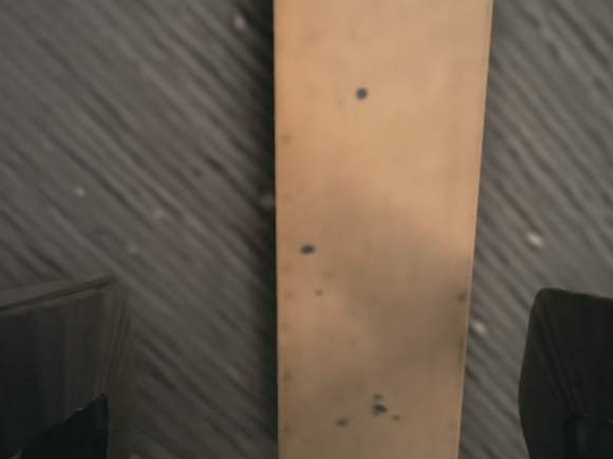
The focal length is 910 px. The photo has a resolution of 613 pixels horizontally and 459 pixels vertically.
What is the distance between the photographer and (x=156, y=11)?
11.3cm

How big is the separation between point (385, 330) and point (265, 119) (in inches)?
1.24

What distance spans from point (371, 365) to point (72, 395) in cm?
5.4

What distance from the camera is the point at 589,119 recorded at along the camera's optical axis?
0.120m

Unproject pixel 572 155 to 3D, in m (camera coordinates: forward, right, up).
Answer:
(0.122, 0.035, 0.010)

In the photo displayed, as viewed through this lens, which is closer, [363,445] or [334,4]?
[334,4]

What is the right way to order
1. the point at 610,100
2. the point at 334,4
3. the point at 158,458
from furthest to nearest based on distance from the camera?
the point at 158,458
the point at 610,100
the point at 334,4

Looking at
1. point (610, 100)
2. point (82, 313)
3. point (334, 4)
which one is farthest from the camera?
point (610, 100)

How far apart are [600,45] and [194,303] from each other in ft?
0.212

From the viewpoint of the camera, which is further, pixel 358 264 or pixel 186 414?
pixel 186 414

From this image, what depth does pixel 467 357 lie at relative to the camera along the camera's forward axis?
134 millimetres

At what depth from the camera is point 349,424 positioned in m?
0.121

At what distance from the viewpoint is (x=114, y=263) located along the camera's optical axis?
0.127 meters

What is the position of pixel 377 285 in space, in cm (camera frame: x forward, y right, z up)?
(11.3, 0.9, -0.7)

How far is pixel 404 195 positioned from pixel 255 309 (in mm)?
33

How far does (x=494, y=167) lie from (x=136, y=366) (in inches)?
2.32

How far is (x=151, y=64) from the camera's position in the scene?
0.116 metres

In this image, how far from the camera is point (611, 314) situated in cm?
7.8

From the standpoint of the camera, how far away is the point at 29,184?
12.2cm

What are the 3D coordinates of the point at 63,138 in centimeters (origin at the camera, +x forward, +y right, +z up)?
(12.0, -3.2, 1.2)

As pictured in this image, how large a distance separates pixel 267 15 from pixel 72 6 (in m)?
0.025

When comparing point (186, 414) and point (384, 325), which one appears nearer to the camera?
point (384, 325)

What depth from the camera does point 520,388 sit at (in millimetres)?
103
